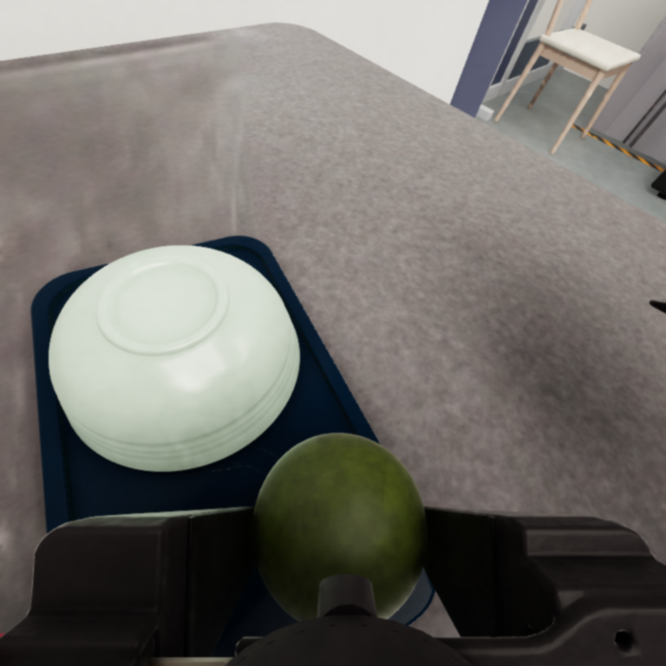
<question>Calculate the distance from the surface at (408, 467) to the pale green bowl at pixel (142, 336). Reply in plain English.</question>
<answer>The direct distance between the surface at (408, 467) and the pale green bowl at pixel (142, 336) works out to 162 mm.</answer>
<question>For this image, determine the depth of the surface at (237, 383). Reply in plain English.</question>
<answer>The distance from the camera to the surface at (237, 383) is 162 mm.</answer>
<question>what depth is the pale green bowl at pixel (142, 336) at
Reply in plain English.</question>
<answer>The depth of the pale green bowl at pixel (142, 336) is 155 mm.</answer>
